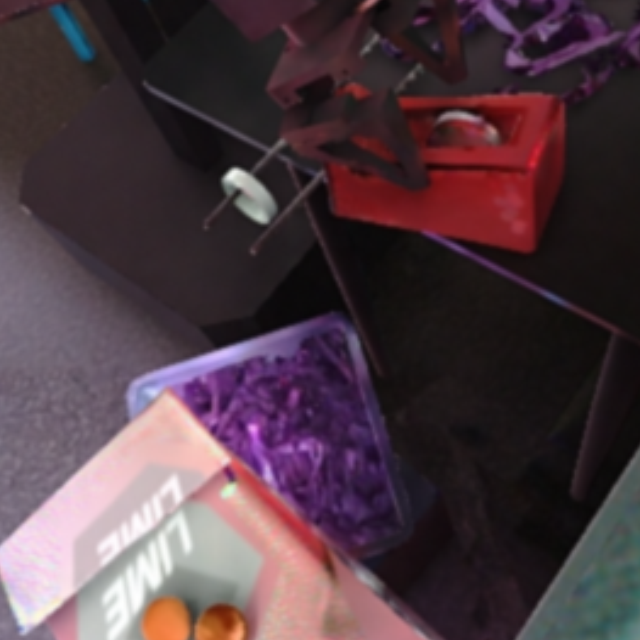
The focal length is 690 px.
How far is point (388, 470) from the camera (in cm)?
75.9
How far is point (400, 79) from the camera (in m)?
0.527
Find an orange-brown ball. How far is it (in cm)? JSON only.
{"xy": [215, 638], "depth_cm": 26.3}
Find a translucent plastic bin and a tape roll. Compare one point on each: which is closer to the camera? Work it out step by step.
Translucent plastic bin: pixel (290, 334), depth: about 85.4 cm
Tape roll: pixel (478, 132), depth: about 40.0 cm
Comparison: 40.0 < 85.4
Closer: tape roll
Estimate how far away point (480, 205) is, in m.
0.423
